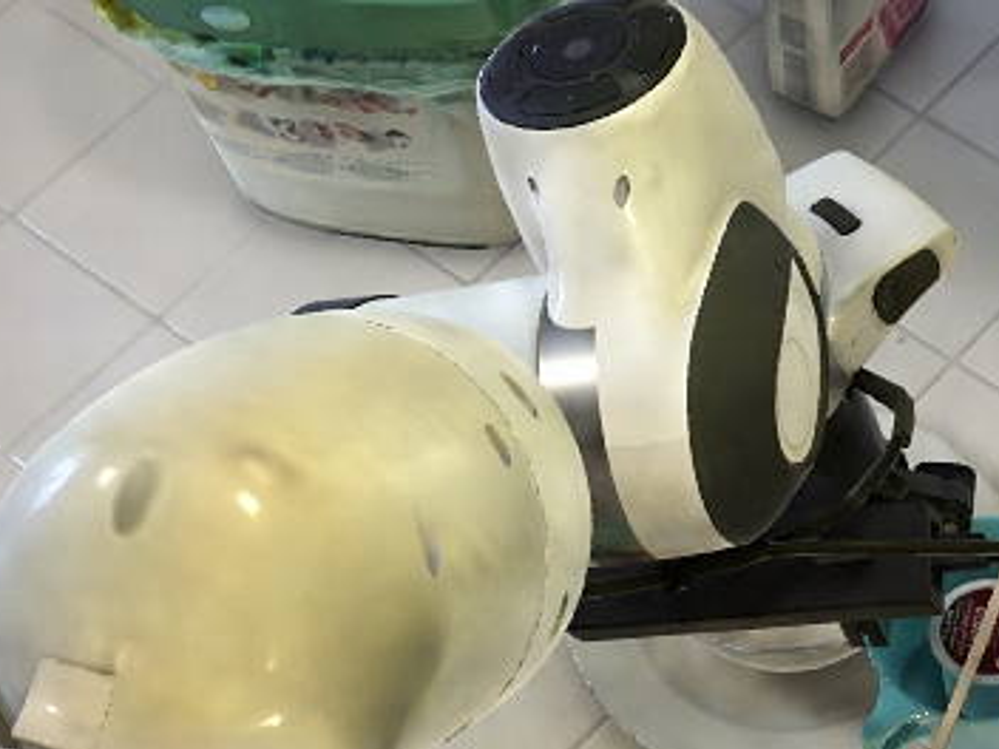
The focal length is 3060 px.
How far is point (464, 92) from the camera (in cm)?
144.1
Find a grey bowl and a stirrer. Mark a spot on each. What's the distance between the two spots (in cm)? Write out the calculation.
Grey bowl: pixel (793, 662), depth ≈ 134.0 cm
Stirrer: pixel (955, 710), depth ≈ 121.5 cm
Difference across the image ≈ 6.5 cm
Depth difference = 134.0 − 121.5 = 12.5 cm
Straight-line distance = √(difference across the image² + depth difference²) = √(6.5² + 12.5²) = 14.1 cm
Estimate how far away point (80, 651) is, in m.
0.631
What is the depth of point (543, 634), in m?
0.734
